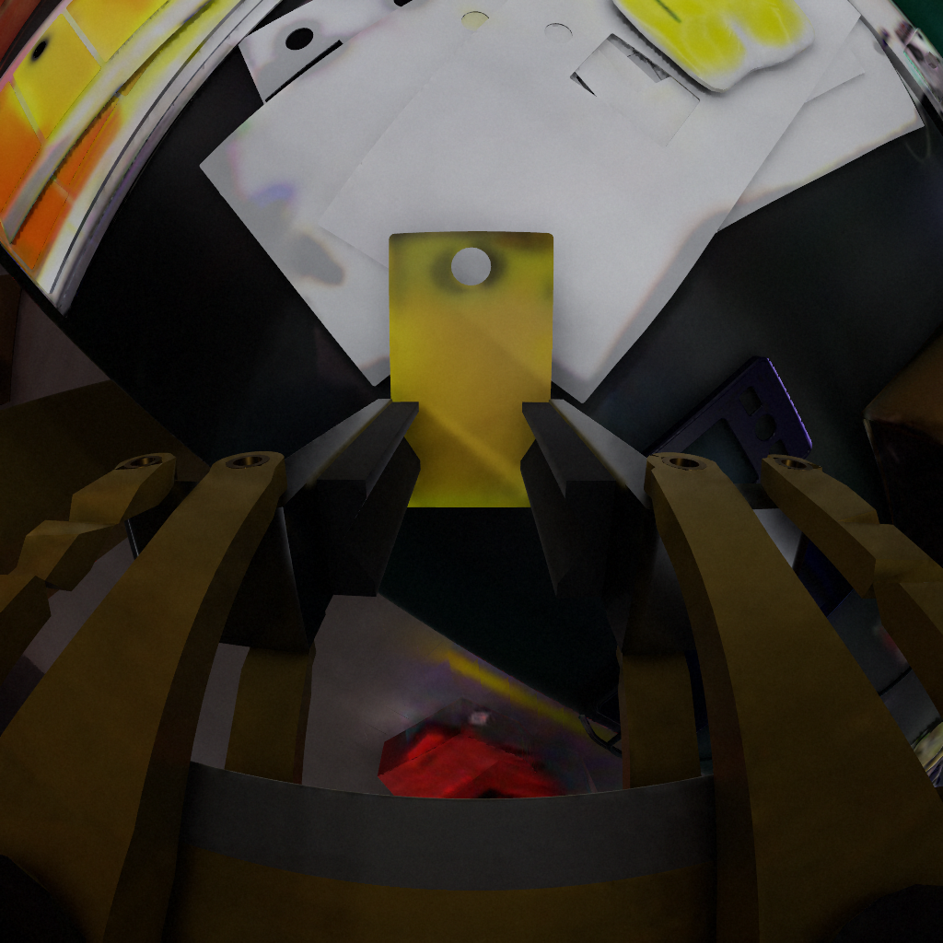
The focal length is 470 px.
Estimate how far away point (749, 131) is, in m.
0.130
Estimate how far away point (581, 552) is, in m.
0.071
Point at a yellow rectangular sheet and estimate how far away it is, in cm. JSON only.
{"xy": [453, 429], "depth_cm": 13.4}
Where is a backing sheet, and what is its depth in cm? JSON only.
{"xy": [101, 84], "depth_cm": 11.3}
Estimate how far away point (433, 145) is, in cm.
13.7
